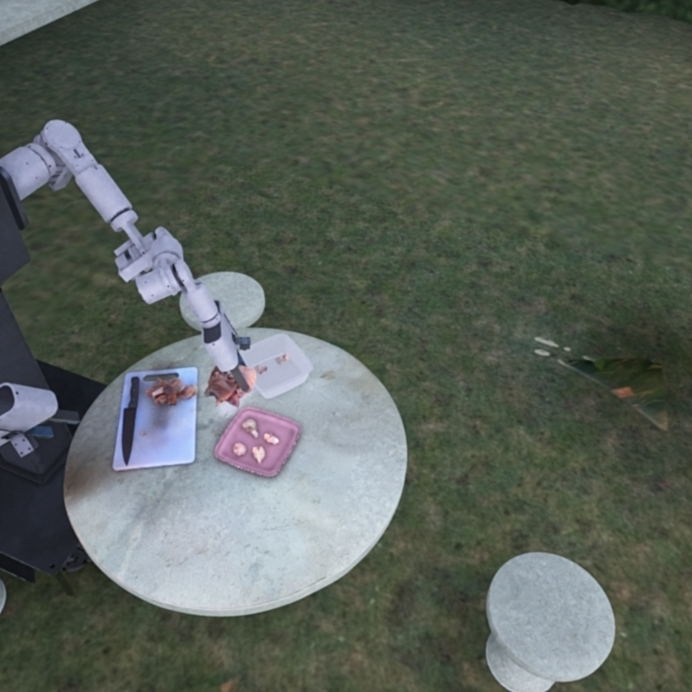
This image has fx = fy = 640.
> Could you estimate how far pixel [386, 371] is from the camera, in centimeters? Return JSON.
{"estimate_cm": 249}
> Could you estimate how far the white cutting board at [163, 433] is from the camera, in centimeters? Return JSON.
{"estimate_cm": 157}
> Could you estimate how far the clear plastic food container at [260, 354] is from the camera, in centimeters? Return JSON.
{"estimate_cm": 174}
